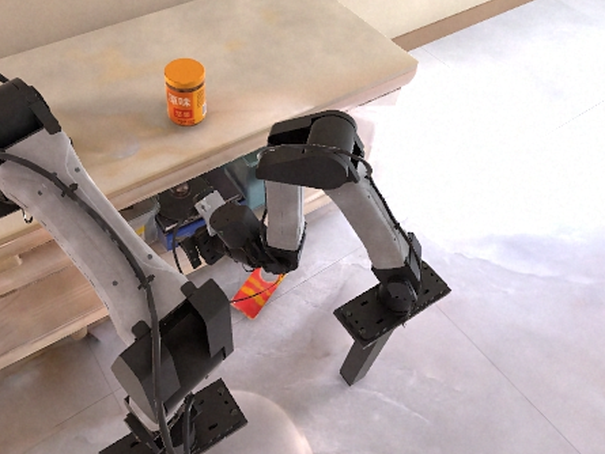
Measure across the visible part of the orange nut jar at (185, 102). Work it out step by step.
Physical span ≈ 7.2 cm
Opposite edges: (167, 103), (205, 101)
Span in pixels = sqrt((205 - 167)^2 + (103 - 101)^2) = 38 px
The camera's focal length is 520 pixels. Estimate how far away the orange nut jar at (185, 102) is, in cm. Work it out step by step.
Depth = focal length * physical span / span in pixels = 520 * 7.2 / 38 = 98.5 cm
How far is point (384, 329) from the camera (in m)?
0.879
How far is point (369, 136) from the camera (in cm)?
131.2
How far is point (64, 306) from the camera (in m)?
1.100
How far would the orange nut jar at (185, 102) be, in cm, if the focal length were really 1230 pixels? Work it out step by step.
Depth = focal length * physical span / span in pixels = 1230 * 7.2 / 38 = 233.1 cm
